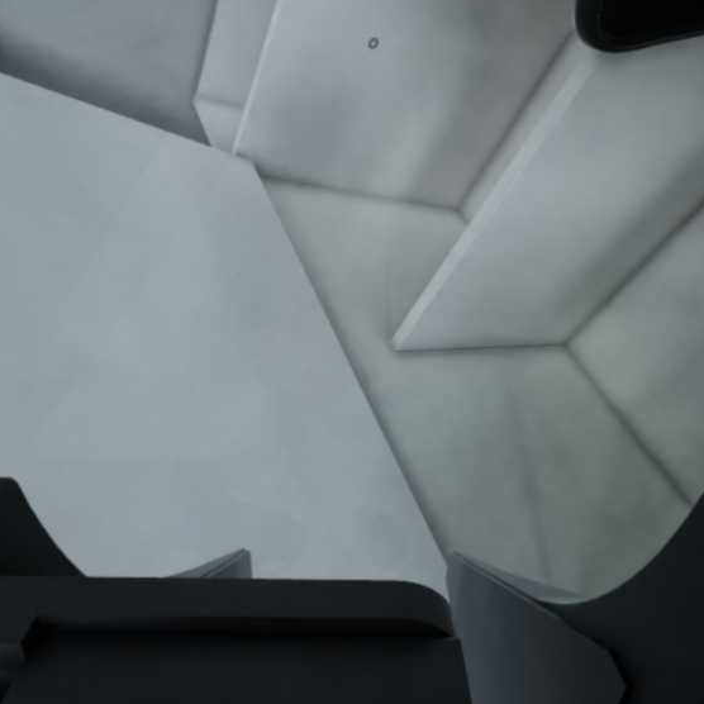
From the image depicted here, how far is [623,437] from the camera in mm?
492

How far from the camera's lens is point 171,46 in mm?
554

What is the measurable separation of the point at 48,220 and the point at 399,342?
25.8 cm

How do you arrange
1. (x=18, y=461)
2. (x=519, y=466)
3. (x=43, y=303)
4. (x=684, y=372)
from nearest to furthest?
(x=18, y=461) < (x=43, y=303) < (x=519, y=466) < (x=684, y=372)

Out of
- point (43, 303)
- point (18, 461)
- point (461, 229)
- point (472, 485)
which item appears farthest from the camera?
point (461, 229)

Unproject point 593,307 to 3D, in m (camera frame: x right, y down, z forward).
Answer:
(0.244, -0.046, 0.520)

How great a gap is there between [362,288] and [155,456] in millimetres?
274

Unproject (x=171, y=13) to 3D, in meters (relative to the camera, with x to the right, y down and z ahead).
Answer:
(-0.187, -0.351, 0.530)

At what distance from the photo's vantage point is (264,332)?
0.344 m

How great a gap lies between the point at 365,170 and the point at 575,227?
0.262m

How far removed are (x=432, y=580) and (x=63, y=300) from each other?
244 mm

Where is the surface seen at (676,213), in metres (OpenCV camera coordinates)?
(0.281, -0.120, 0.441)

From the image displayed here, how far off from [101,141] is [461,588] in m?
0.398

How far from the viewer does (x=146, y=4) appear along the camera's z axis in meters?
0.516

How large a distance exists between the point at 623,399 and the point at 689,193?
0.654 ft

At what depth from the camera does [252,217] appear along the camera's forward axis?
436 millimetres

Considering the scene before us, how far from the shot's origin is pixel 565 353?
1.813 feet

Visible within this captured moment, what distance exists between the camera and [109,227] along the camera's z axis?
329 millimetres

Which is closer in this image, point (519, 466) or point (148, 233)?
point (148, 233)

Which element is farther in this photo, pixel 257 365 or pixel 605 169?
pixel 605 169

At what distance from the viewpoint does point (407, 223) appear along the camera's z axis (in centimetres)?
60.1

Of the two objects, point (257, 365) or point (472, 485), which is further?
point (472, 485)

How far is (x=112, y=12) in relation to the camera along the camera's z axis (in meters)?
0.510
